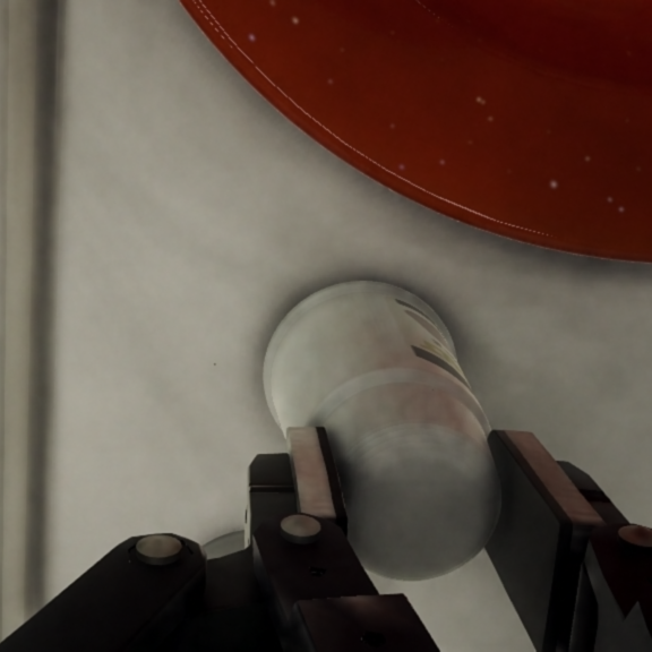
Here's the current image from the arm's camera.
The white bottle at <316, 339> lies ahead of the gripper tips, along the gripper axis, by 3.1cm.
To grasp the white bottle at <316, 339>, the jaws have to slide left.
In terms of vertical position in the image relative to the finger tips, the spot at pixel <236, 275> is further up.
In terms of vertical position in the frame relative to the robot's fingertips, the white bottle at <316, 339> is further up.
